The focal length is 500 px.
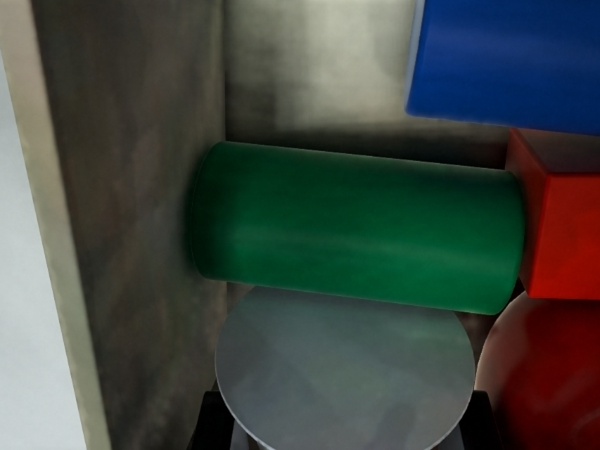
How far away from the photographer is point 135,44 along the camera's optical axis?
68 millimetres

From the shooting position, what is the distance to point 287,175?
0.09 meters

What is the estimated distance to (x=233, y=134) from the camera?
114mm

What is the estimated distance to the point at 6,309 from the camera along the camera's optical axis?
0.508 ft

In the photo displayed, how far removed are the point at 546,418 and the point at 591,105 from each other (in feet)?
0.18

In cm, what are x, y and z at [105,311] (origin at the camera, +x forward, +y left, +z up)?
(6.9, 2.6, -1.2)

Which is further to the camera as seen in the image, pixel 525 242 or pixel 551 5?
pixel 525 242

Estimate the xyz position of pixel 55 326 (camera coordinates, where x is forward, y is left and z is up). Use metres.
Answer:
(0.155, 0.074, -0.031)

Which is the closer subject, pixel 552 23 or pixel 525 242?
pixel 552 23

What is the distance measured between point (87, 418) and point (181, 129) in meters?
0.05

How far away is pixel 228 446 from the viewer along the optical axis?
0.295 feet

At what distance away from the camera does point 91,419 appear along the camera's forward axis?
0.07m

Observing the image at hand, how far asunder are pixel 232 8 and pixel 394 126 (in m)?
0.04

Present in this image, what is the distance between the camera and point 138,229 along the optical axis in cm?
7.6

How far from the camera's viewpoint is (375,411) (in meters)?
0.09

